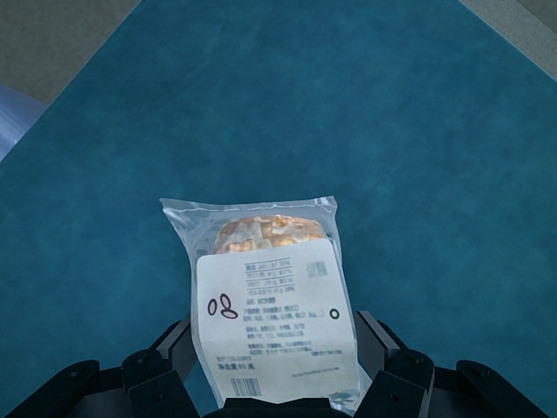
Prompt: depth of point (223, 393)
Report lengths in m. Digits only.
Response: 0.097

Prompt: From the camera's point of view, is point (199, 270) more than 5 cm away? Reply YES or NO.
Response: YES

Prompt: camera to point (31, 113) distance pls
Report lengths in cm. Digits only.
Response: 55.0

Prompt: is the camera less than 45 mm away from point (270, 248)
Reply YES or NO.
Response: NO

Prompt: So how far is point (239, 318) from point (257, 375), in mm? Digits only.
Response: 26

